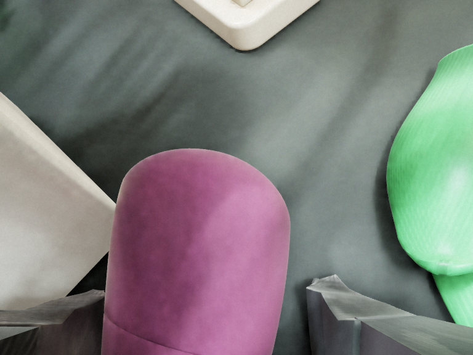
Does the direction the gripper faces take it within 0.05 m of the spot at pixel (x=299, y=308)?
Answer: Yes.
How would the gripper need to translate, in its own coordinates, for its tips to touch the spot at pixel (x=152, y=109)? (Unit: m) A rough figure will do.
Answer: Left 0.02 m, then up 0.04 m, then forward 0.05 m.
Does the spot at pixel (x=94, y=104) lie left or right of the jaws?
Answer: Left.
gripper cam: up or down to line up with the spot at pixel (x=94, y=104)?
Answer: Up.
